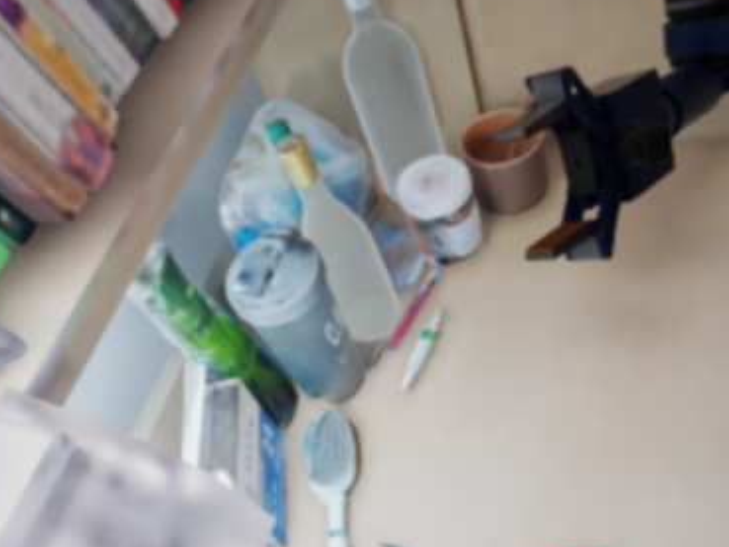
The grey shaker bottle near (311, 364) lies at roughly 74 cm from the camera.
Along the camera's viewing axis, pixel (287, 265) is 67 cm out.
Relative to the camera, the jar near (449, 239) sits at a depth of 85 cm.
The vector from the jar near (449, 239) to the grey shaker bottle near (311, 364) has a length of 22 cm.
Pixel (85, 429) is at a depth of 28 cm.
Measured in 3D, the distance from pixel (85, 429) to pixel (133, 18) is 25 cm.
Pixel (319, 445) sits 73 cm from the camera.
